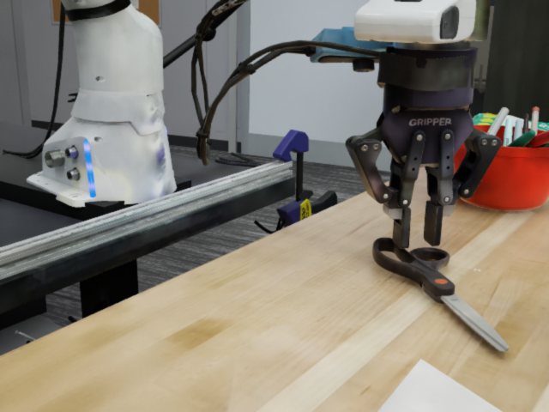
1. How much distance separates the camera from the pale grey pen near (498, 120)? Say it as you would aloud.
Eighty-four centimetres.
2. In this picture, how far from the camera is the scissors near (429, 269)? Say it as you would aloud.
Fifty-six centimetres.
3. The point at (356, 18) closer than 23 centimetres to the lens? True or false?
False.
